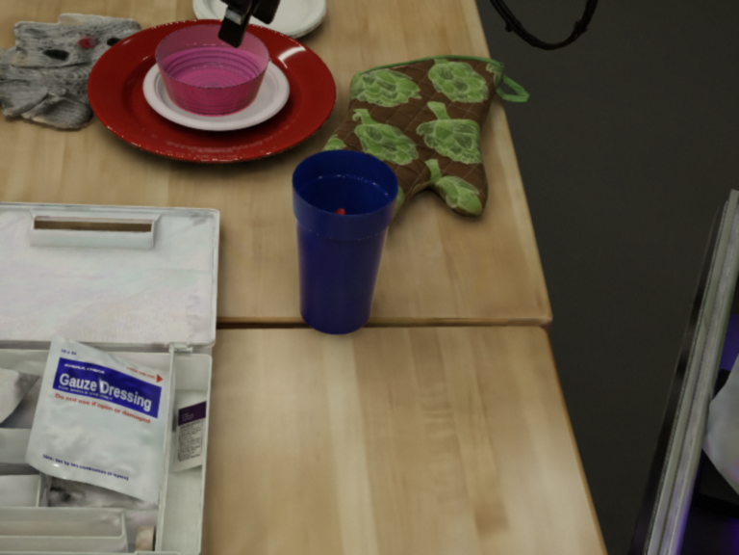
Please tell me the depth of the pink bowl at (198,79) as seen from the camera. Use metres.
1.4 meters
Please tell me the depth of the blue plastic cup at (327,283) as seen from the camera. Use metres.
1.1 meters
Please tell me the depth of the spot at (0,173) as seen from the camera. Use metres.
1.3 meters
Please tell me the depth of the spot at (686,371) as seen from the camera. Use metres.
1.3 meters
Please tell me the depth of the brown oven mitt at (386,116) as seen from the camera. Use metres.
1.4 meters
Please tell me the depth of the spot at (373,302) as seen from the camera. Use metres.
1.2 meters
how far between the pink bowl at (198,79) and the brown oven mitt at (386,116)
Use metres.
0.2 meters
